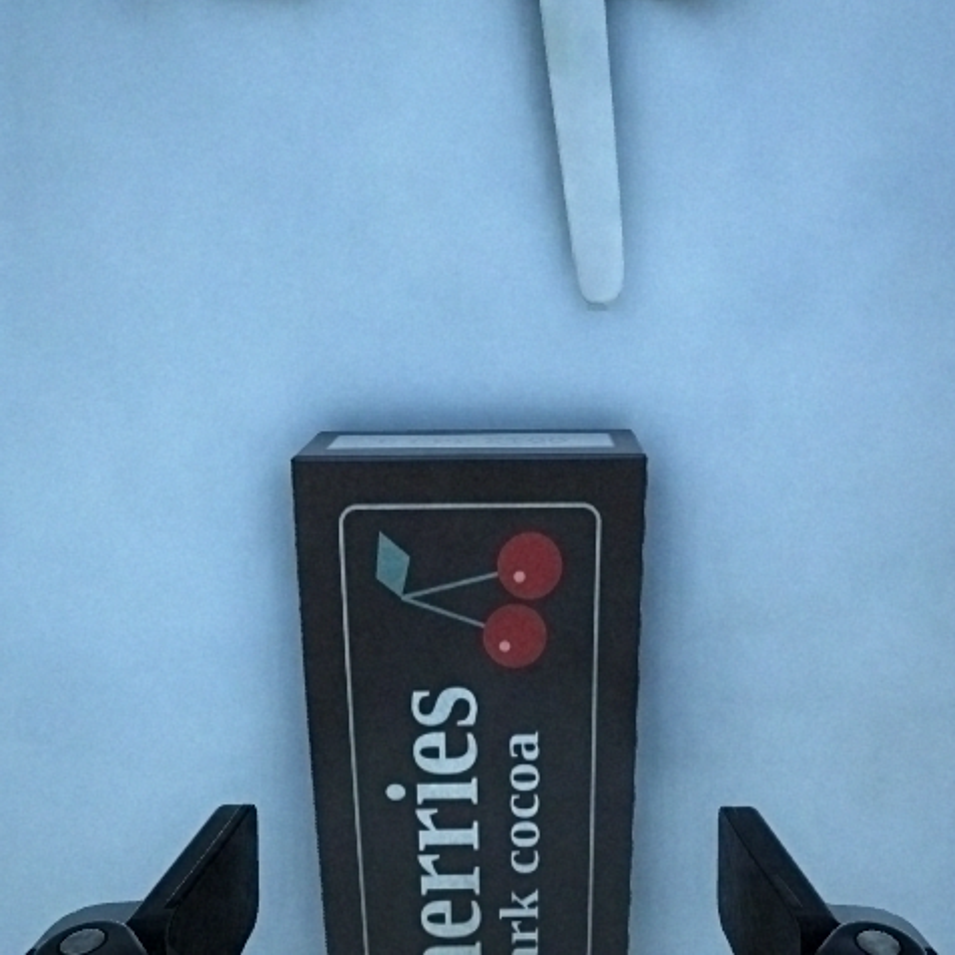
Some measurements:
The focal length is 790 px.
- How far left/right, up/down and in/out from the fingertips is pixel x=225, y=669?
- It needs 5.7 cm left, 2.6 cm up and 1.2 cm forward.
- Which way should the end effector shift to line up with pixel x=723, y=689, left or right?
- Pixel x=723, y=689? right.
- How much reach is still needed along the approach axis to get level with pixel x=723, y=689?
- Close to 1.6 cm.
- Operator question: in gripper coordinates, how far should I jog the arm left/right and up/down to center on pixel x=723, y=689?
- The sideways and vertical offset from the gripper's axis to pixel x=723, y=689 is 5.0 cm right and 2.0 cm up.
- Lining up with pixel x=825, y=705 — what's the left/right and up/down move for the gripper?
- 7.3 cm right and 1.6 cm up.
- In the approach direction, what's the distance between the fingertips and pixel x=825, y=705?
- 1.7 cm more.
